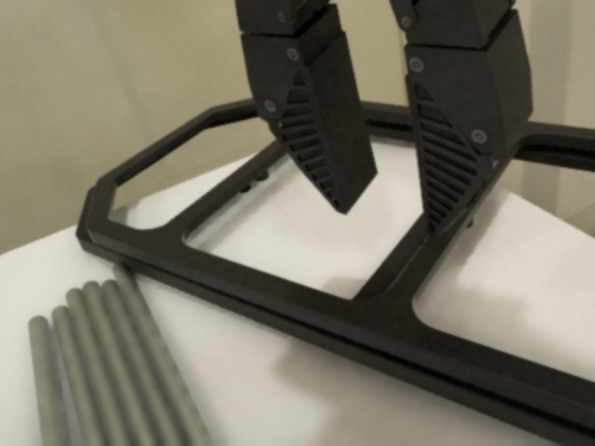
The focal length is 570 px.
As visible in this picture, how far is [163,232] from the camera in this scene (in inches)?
11.87

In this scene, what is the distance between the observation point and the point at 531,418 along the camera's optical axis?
19.2cm

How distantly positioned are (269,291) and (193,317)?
53 millimetres

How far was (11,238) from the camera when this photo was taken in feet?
2.008

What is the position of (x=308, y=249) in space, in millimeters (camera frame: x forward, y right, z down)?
(309, 6, 14)

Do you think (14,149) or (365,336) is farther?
(14,149)

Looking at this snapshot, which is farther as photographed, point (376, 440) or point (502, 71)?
point (376, 440)

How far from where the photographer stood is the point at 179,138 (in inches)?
15.56

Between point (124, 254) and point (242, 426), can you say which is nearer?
point (242, 426)

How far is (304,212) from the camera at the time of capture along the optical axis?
1.111ft

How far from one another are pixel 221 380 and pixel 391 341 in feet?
0.255

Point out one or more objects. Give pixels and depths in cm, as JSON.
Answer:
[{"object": "grey metal rod", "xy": [89, 410], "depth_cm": 23.6}, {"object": "silver metal rod", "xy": [158, 356], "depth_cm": 25.3}]

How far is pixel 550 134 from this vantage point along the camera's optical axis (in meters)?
0.314

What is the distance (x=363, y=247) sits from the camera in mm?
302

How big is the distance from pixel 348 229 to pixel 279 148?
0.074 metres

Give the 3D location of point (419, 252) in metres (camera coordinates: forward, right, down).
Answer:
(0.252, 0.054, 0.013)

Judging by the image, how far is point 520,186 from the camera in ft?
3.137

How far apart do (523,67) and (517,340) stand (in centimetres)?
12.0
